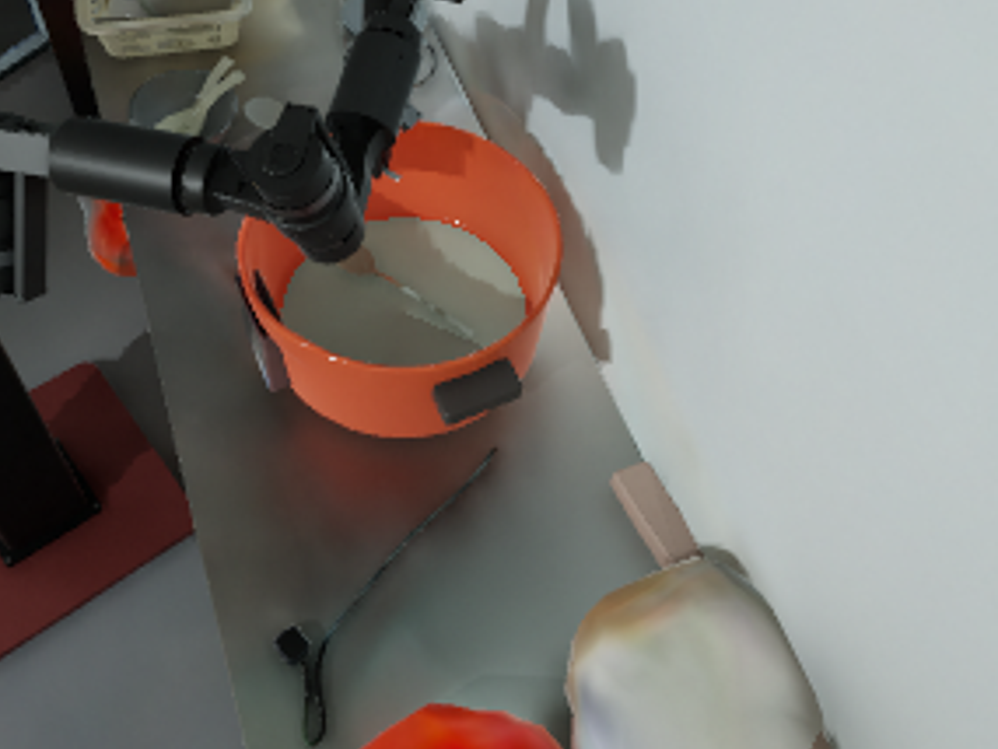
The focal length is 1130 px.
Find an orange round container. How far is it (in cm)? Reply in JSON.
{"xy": [509, 253], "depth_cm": 171.1}
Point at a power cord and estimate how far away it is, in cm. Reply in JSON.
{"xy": [288, 649], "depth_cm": 135.6}
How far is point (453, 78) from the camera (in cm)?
199.6
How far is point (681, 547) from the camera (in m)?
1.46
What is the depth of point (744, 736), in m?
1.19
